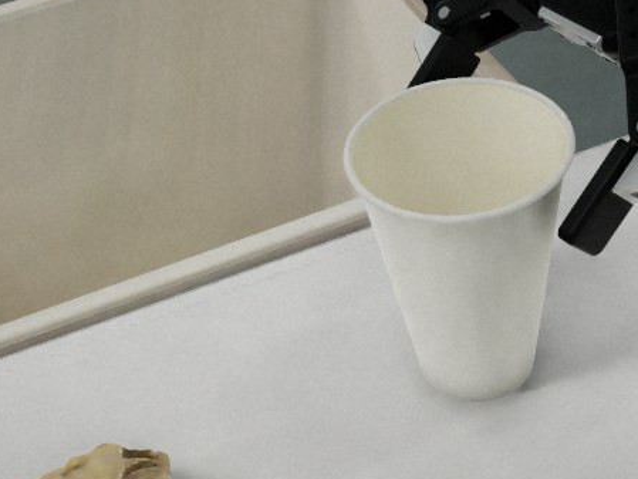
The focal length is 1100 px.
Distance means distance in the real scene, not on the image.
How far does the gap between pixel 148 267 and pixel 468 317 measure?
0.529 meters

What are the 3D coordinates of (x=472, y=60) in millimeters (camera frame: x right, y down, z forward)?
(59, -69, 420)

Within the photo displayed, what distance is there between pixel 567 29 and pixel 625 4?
0.030m

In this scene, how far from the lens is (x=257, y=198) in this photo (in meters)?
0.879

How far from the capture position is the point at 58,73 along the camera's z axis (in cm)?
76.8

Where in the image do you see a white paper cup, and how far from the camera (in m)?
[453,186], 0.426 m

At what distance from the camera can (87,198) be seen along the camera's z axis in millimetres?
829

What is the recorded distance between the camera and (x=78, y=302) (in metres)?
0.512

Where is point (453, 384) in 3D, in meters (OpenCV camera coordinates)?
(0.052, 0.056, 0.424)

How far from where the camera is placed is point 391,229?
0.367 m

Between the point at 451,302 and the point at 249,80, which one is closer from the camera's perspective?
the point at 451,302

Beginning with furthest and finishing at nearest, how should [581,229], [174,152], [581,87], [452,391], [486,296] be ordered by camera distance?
1. [581,87]
2. [174,152]
3. [452,391]
4. [486,296]
5. [581,229]

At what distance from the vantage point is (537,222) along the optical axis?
362 millimetres

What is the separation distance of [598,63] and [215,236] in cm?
117.6

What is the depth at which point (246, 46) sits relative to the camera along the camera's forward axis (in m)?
0.803

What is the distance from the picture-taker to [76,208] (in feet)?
2.724

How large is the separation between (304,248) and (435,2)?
0.490 feet
